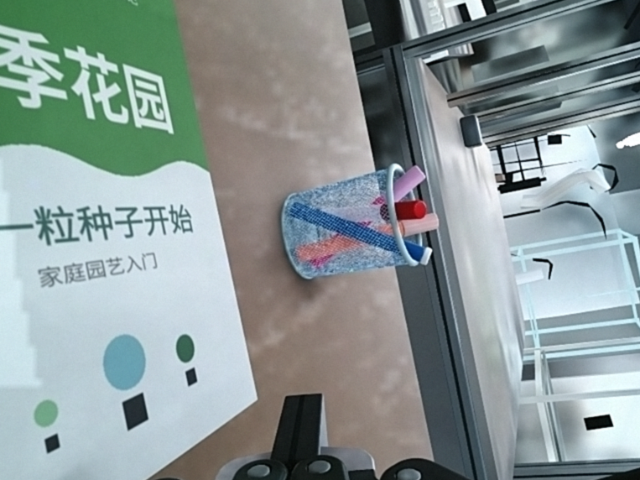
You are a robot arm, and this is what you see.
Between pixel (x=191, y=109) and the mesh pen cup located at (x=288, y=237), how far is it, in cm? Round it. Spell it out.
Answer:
twenty-one centimetres
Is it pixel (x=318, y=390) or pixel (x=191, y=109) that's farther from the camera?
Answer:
pixel (x=318, y=390)
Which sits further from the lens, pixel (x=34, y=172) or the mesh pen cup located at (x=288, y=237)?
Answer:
the mesh pen cup located at (x=288, y=237)
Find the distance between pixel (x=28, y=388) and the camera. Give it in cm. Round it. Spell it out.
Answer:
seventeen centimetres
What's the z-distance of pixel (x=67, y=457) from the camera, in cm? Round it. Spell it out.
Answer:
eighteen centimetres
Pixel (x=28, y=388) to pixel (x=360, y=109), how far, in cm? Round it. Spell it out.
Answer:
sixty-six centimetres
